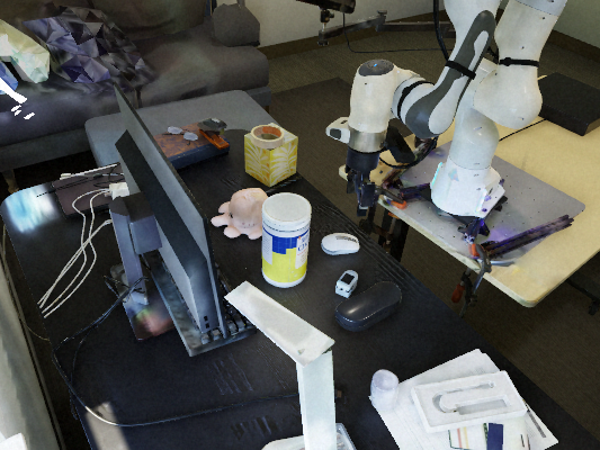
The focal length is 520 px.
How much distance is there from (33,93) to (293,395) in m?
2.064

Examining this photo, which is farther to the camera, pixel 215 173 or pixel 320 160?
pixel 320 160

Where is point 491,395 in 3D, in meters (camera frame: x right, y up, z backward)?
(0.375, -0.334, -1.012)

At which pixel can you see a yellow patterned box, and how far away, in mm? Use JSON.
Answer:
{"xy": [263, 169], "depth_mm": 1498}

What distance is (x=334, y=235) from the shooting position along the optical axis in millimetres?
1329

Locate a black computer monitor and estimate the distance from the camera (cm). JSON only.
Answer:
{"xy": [163, 196], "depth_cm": 101.6}

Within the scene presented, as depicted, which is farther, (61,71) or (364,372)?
(61,71)

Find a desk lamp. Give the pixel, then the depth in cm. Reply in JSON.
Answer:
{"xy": [306, 340], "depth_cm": 63.9}

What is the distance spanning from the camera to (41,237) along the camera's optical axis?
4.326ft

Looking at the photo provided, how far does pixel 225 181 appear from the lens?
1.536 meters

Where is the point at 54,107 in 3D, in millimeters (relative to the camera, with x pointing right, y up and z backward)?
(-1130, 542, -2372)

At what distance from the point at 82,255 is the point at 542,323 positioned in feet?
5.887

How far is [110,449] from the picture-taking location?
0.920m

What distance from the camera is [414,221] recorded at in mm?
1418

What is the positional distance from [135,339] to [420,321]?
629mm

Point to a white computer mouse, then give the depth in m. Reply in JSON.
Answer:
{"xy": [331, 243], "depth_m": 1.314}

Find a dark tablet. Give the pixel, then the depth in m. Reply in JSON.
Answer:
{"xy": [68, 197], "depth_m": 1.424}

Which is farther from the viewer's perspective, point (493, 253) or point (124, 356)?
point (493, 253)

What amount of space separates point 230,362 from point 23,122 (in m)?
1.840

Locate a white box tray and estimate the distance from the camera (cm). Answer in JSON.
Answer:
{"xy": [469, 408], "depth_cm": 100.4}

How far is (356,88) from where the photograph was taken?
1042 millimetres

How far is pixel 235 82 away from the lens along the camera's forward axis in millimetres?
2839

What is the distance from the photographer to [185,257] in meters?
0.912
